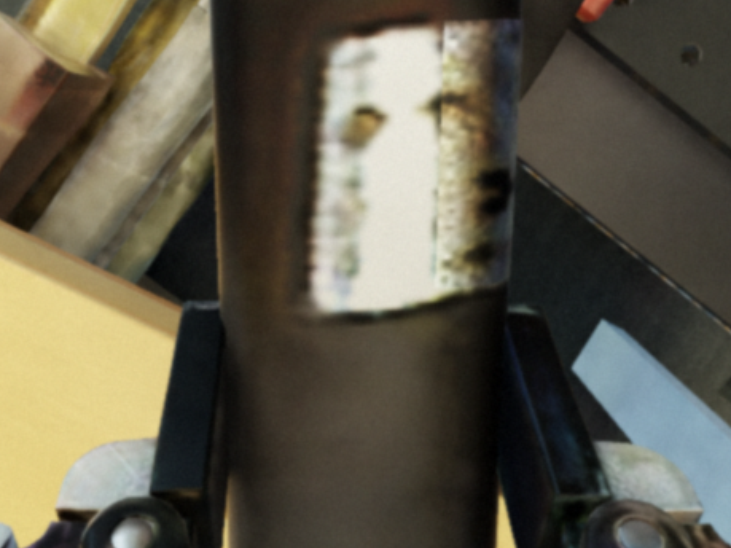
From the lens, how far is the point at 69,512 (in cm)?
9.9

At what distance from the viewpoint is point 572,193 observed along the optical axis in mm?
252

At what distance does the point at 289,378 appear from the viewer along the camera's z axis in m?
0.121

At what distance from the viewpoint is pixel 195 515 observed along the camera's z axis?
101mm

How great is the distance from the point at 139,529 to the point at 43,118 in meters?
0.569

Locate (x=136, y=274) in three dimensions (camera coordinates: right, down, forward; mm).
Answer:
(-225, 1, 789)

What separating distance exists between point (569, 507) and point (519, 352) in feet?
0.081

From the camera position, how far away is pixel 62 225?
0.700 meters

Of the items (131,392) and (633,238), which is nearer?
(633,238)

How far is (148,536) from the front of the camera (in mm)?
90

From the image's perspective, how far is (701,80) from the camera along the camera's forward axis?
0.233 meters

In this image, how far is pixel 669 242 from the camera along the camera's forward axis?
0.845 feet

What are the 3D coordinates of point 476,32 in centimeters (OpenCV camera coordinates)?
(1.5, -3.3, 11.1)

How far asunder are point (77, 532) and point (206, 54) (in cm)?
61.9

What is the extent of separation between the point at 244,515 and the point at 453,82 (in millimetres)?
72

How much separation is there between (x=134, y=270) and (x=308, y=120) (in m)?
0.704

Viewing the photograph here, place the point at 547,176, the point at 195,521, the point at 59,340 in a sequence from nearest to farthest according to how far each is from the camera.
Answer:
the point at 195,521 < the point at 547,176 < the point at 59,340

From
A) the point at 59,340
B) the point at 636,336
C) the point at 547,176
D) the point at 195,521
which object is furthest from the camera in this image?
the point at 636,336

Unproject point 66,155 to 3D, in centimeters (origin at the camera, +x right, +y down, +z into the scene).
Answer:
(-26.9, -10.7, 71.7)

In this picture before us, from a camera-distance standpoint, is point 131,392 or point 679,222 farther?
point 131,392

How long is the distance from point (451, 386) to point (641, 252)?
154 mm

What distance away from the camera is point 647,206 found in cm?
25.4

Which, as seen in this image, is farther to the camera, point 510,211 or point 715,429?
point 715,429
